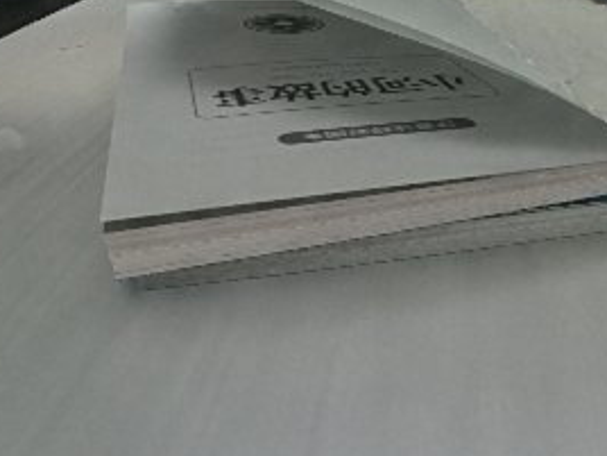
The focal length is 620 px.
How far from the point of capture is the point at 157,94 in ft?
0.626

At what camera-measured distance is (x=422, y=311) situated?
0.438 feet

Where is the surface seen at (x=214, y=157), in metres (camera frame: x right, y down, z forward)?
(-0.022, -0.018, 0.152)

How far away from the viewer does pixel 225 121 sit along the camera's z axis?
0.171 m

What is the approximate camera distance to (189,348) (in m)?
0.124

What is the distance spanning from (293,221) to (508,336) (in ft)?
0.175

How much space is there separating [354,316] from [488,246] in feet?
0.144

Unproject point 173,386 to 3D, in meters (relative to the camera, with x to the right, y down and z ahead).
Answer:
(-0.025, 0.031, 0.114)

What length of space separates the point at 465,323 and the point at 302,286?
0.038 metres

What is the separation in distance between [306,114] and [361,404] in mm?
91

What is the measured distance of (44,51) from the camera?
14.05 inches

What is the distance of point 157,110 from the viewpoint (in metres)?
0.180

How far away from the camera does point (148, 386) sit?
11.4 centimetres

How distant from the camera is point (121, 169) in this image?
0.148 m

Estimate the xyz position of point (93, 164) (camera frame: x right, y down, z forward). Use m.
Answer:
(-0.071, -0.022, 0.203)

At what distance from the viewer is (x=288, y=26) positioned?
26.1cm
